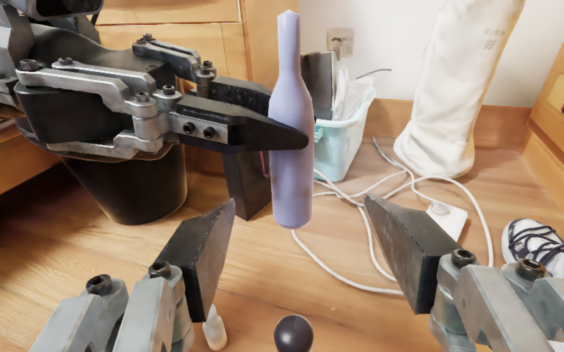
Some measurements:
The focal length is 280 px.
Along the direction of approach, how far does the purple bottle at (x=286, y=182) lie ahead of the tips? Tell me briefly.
1.1 centimeters along the approach axis.
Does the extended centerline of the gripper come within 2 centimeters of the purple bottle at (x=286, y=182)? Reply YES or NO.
YES.
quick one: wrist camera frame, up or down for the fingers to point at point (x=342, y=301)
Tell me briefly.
Nudge it down.
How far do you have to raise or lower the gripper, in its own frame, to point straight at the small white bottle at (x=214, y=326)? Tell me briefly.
Move the gripper 26.6 centimeters down.
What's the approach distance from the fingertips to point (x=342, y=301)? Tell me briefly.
About 24.1 centimeters, forward only.
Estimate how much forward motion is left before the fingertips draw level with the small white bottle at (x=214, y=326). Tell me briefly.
About 16.5 centimeters along the axis.
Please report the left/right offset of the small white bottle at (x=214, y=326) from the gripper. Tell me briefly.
Just about 10.1 centimeters left.
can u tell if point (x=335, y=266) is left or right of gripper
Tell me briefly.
Right!
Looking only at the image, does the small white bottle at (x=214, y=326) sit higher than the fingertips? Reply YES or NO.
NO.
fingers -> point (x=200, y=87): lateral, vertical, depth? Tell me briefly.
Go 5.4 centimeters left, 5.0 centimeters up and 3.9 centimeters forward.
